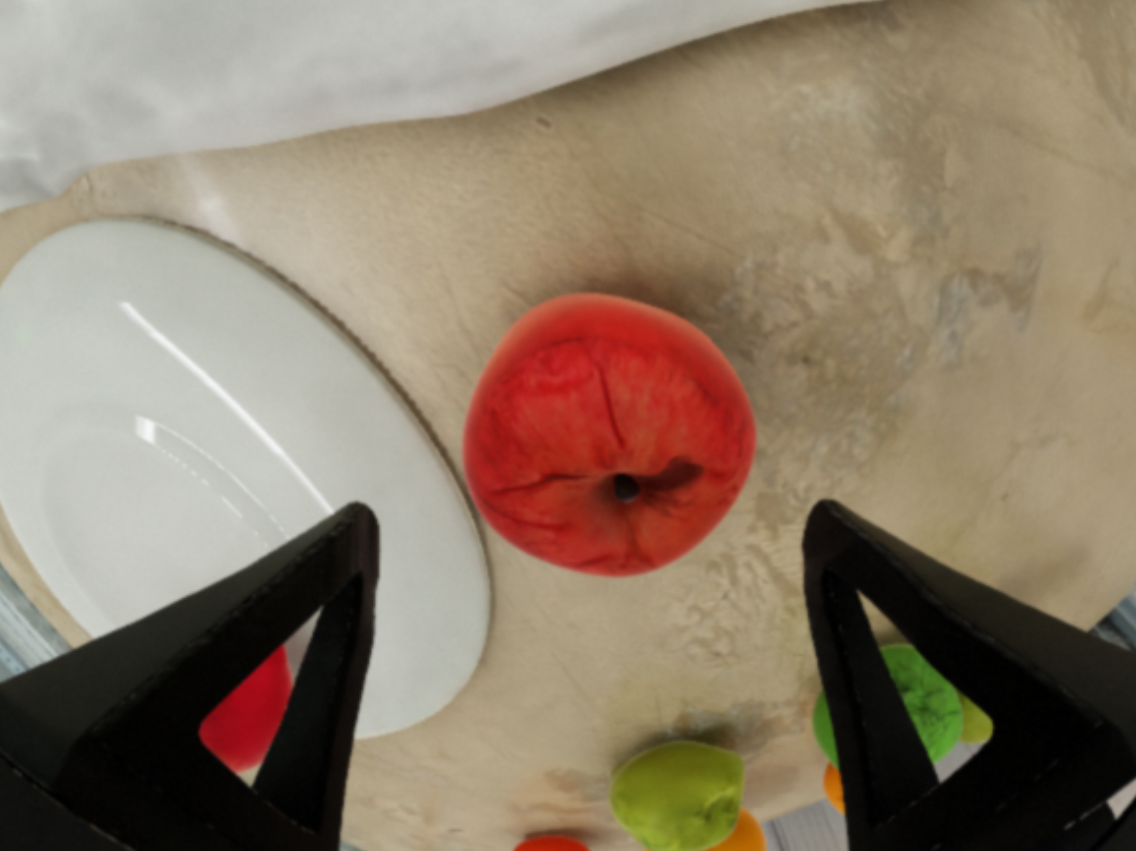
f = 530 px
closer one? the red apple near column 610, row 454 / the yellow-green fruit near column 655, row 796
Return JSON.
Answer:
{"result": "red apple"}
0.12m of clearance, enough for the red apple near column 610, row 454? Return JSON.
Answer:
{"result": true}
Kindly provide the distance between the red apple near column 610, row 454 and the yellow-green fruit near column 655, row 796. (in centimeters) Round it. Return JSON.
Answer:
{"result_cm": 20}
